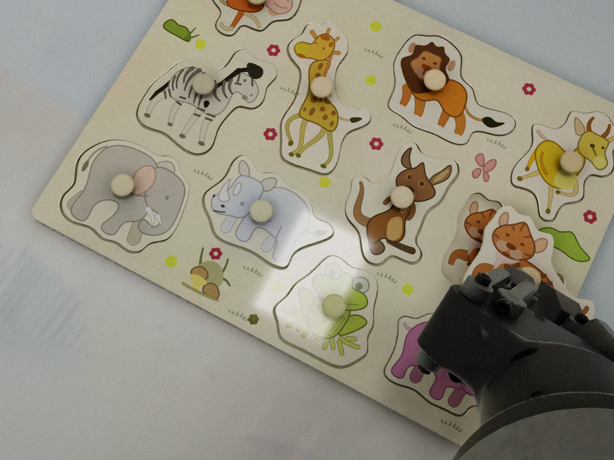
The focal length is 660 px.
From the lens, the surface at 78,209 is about 37.4 cm away.
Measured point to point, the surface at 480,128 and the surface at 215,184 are 15.7 cm apart.
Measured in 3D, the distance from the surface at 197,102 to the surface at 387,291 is 15.5 cm.
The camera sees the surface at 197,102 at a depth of 38.8 cm.
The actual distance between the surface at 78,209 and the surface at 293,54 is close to 15.5 cm.
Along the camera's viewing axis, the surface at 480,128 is 38.7 cm out.
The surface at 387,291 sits 36.6 cm from the camera.
